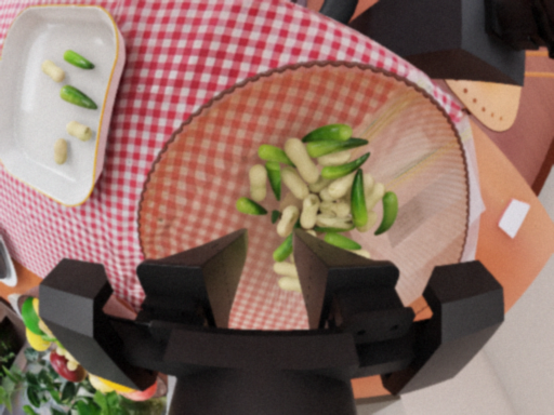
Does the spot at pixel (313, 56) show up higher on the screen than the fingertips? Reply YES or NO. YES
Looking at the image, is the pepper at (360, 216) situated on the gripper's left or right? right
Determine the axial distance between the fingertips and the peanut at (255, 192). approximately 6.4 cm
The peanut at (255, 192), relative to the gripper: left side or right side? left
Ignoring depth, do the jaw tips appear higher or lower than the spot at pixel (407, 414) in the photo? higher
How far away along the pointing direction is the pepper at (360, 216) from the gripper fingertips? approximately 5.5 cm
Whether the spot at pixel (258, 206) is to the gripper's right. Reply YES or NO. NO
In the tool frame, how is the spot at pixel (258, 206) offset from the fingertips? 1.3 cm to the left, 1.5 cm down, 7.1 cm forward
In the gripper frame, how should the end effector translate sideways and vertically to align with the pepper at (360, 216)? 8.0 cm to the right, 1.7 cm down
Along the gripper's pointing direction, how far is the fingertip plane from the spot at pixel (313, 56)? approximately 8.2 cm
